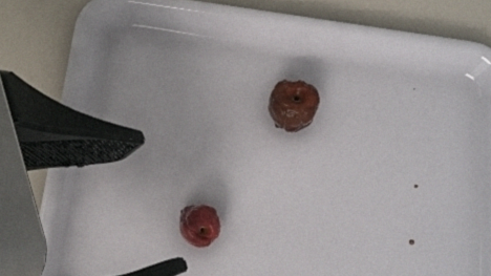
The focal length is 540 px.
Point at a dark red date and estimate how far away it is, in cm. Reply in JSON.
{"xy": [296, 113], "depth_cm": 28.4}
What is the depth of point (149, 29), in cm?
31.2
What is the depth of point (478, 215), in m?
0.301
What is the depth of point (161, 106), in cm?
30.4
